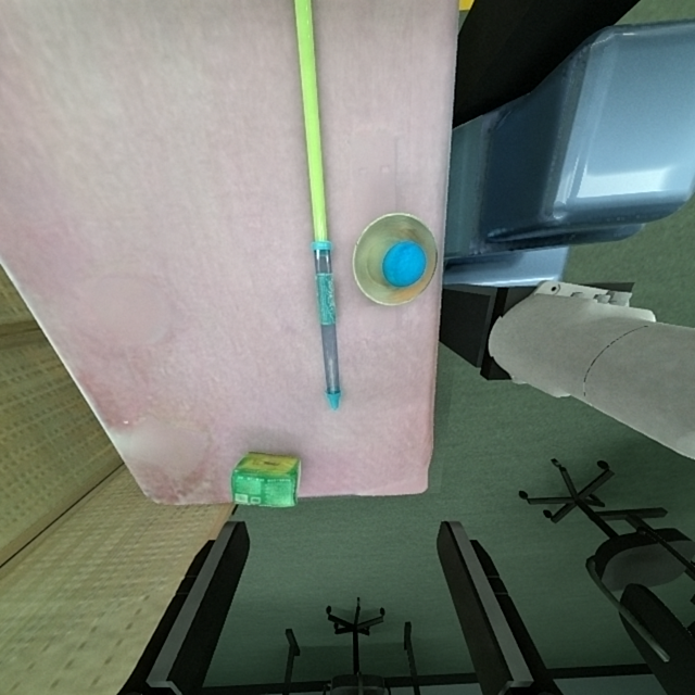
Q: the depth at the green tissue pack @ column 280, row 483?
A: 16.4 in
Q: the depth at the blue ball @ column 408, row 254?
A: 10.5 in
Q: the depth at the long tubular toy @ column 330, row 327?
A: 13.1 in
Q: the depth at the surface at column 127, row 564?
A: 17.4 in
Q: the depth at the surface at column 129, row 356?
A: 14.9 in
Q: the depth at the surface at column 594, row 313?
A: 9.9 in
